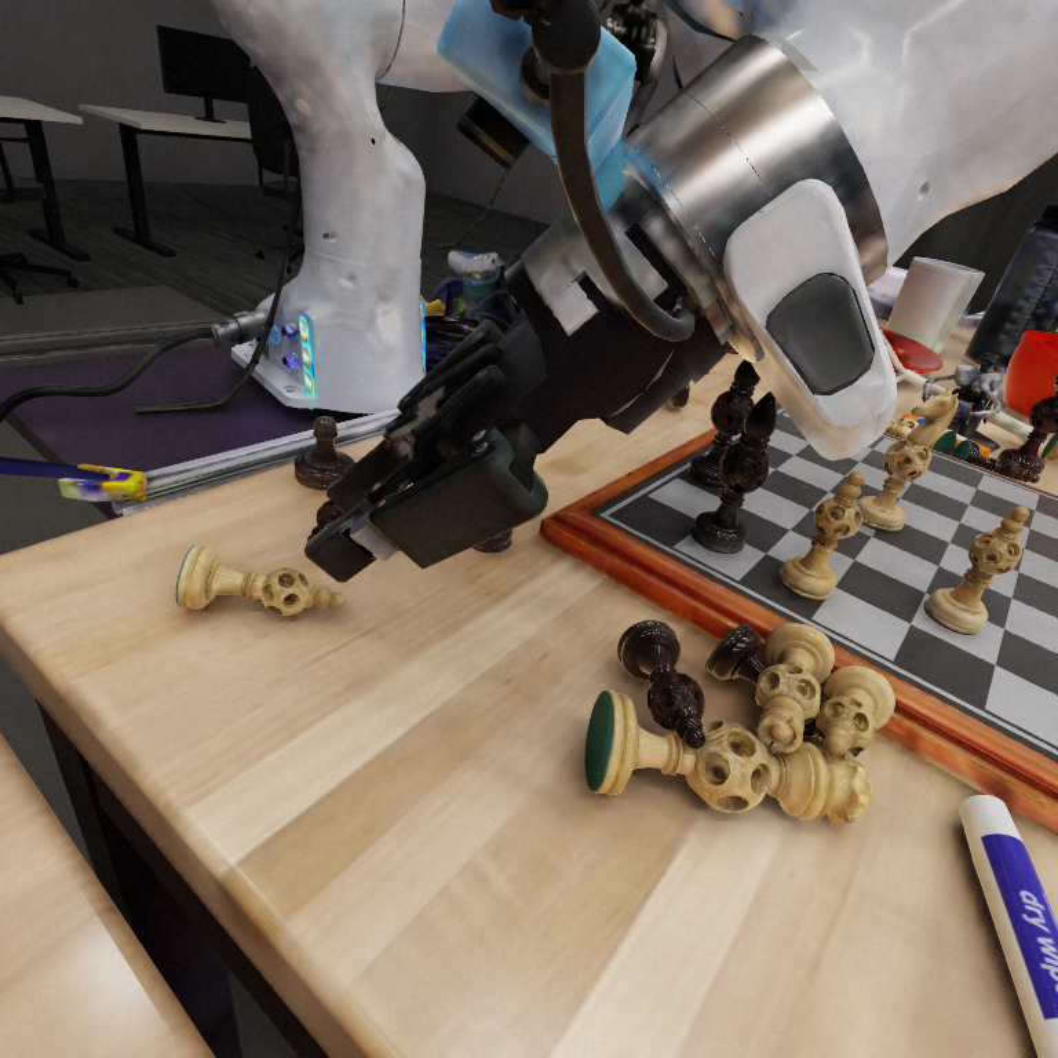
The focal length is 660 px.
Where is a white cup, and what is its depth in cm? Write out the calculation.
Location: (930, 325)
Endpoints: (902, 285), (962, 314)
Size in pixels = √((962 − 902)² + (314 − 285)²) = 67 px
Real size ≈ 9.0 cm
Depth = focal length × real size / size in pixels = 660 × 9.0 / 67 = 88.7 cm
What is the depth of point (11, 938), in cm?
17.9
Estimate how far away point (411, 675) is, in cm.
28.1
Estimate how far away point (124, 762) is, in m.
0.230
